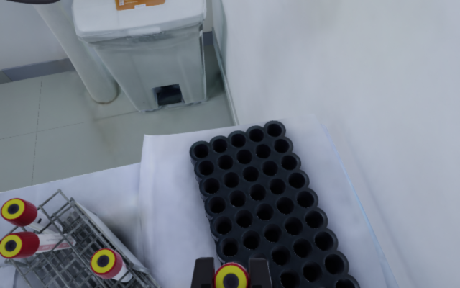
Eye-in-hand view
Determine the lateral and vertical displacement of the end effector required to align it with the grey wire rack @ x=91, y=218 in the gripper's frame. left by 10.8 centimeters; down by 3.2 centimeters
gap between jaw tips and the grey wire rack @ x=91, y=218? 14.1 centimeters
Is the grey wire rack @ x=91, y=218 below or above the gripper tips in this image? above
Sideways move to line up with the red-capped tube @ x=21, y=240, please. left by 12.9 centimeters
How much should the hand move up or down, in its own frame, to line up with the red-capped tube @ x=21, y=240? down by 1.6 centimeters
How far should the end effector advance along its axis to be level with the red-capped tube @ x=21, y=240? 3.9 centimeters
